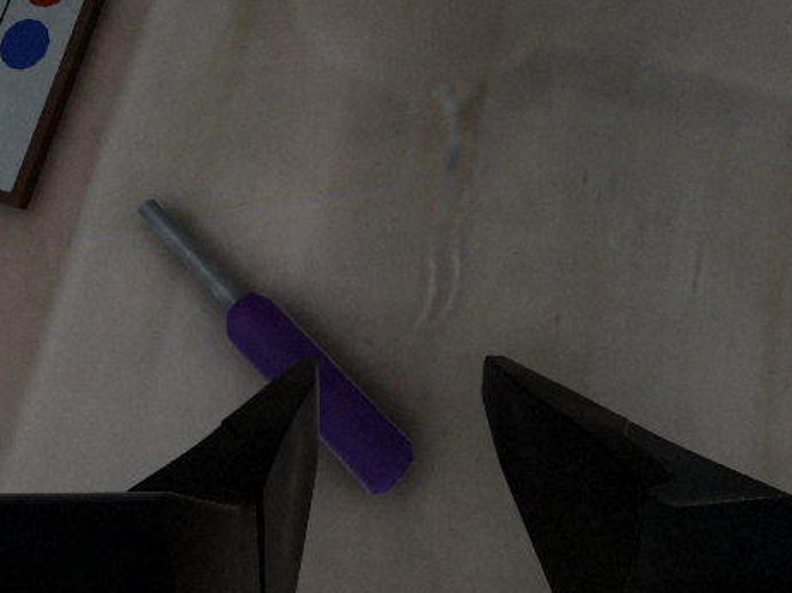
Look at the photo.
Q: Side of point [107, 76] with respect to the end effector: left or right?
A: Left
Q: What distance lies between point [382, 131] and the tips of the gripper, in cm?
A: About 9.9 centimetres
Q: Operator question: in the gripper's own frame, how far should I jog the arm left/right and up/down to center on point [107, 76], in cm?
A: Left: 10.8 centimetres and up: 7.3 centimetres
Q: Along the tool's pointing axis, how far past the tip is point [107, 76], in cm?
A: About 10.9 centimetres
